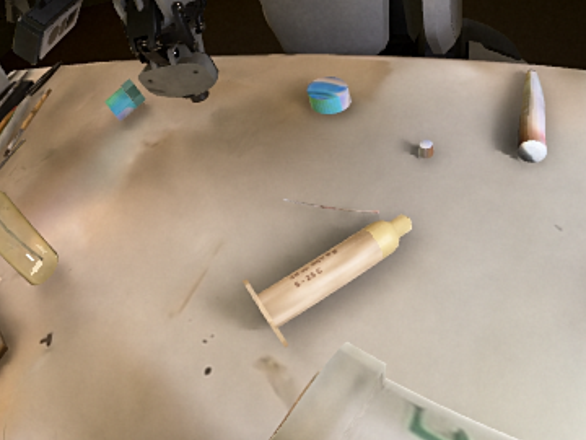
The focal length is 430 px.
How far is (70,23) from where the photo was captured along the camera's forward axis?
0.995 ft

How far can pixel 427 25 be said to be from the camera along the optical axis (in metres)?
0.45

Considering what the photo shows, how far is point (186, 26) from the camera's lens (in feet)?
0.90

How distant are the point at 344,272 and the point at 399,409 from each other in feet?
0.34

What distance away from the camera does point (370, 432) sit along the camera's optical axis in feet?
0.31

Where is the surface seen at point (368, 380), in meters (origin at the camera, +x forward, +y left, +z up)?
(0.105, -0.018, -0.041)

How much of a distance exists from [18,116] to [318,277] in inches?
18.65

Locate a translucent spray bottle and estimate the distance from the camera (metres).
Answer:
(25, 250), 0.251 metres

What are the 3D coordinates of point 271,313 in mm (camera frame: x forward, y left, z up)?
(197, 11, -43)

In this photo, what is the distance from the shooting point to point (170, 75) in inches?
11.93

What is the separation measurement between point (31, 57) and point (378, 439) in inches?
13.12

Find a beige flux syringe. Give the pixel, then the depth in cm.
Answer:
(303,279), 20.2 cm

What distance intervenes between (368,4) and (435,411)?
42.4 cm

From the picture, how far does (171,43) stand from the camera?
0.28 m

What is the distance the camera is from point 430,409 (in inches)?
4.12

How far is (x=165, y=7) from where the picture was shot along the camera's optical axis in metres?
0.26
